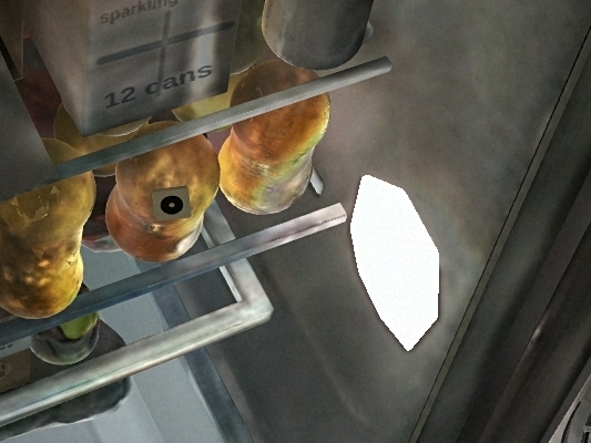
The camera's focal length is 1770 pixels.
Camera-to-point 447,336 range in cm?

102.1 cm

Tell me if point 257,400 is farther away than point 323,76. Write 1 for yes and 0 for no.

1

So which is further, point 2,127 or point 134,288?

Point 134,288

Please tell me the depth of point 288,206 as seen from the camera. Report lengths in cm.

107.8 cm

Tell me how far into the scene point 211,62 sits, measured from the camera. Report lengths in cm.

90.0 cm

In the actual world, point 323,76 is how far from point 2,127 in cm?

17.4 cm

